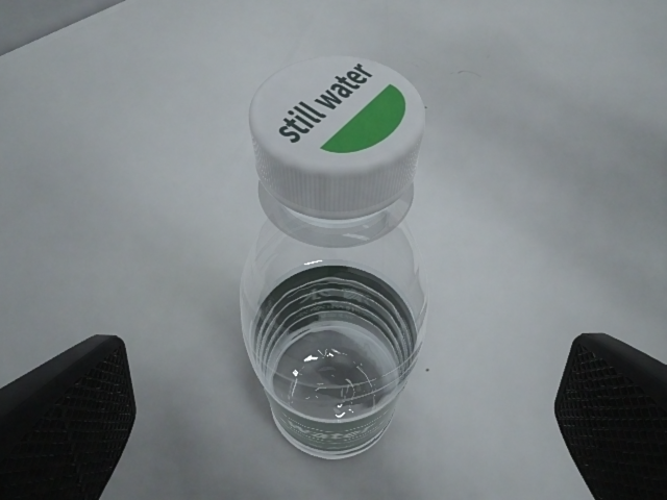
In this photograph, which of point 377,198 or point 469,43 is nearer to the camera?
point 377,198

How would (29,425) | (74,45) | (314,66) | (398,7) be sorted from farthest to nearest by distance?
(398,7), (74,45), (314,66), (29,425)

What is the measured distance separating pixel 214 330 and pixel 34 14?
369 millimetres

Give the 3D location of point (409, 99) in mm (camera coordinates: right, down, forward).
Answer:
(13, -26, 77)

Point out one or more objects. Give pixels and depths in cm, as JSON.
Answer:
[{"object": "white bottle cap", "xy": [348, 152], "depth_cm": 7.0}]

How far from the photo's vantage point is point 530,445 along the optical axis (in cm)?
21.4

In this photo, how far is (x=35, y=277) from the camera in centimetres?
26.5

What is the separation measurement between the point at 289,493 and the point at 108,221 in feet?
0.658

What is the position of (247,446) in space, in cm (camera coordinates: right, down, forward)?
(-4.1, 9.5, 21.3)

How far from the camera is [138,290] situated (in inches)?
10.25

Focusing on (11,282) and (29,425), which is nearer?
(29,425)

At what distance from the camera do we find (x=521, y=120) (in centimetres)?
34.6

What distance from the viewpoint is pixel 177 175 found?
0.311 meters

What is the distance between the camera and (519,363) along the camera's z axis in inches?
9.32

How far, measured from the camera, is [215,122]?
0.343 meters

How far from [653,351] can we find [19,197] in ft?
1.318

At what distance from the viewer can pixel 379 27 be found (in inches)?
16.47

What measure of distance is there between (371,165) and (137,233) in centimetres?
25.1
